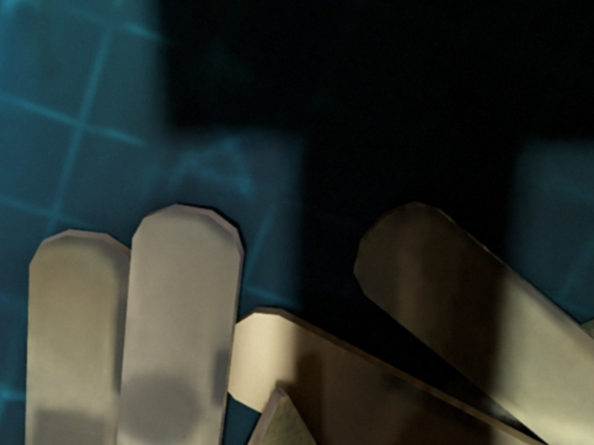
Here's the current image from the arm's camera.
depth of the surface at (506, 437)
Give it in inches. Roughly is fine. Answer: around 4 inches
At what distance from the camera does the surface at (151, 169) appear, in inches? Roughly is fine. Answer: around 4 inches
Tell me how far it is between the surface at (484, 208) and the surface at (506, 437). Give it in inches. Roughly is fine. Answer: around 1 inch
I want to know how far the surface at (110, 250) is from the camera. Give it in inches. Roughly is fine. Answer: around 4 inches
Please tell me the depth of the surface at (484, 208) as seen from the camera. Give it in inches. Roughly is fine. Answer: around 4 inches
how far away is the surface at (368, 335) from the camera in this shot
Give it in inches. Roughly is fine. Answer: around 4 inches
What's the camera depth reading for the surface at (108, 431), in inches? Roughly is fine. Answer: around 4 inches
